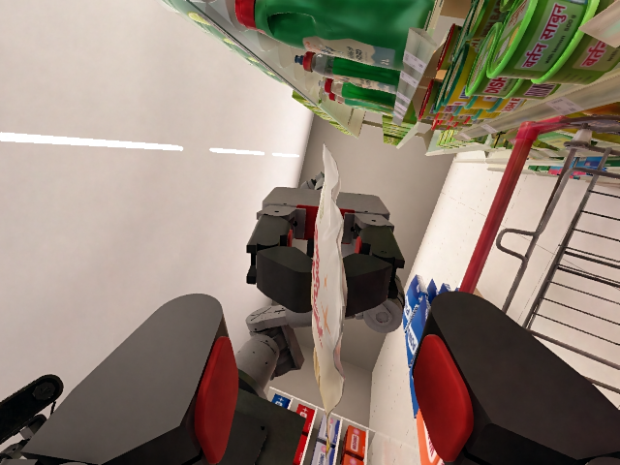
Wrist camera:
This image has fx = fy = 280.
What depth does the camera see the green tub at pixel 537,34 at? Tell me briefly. Roughly 35.9 cm from the viewpoint.
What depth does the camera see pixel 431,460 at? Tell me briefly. Roughly 122.4 cm from the viewpoint.
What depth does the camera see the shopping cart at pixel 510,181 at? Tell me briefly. Roughly 53.5 cm from the viewpoint.
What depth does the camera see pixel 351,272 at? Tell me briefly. Roughly 22.2 cm from the viewpoint.
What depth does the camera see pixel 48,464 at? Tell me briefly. Roughly 6.7 cm from the viewpoint.
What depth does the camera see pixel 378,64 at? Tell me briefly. Roughly 49.4 cm from the viewpoint.
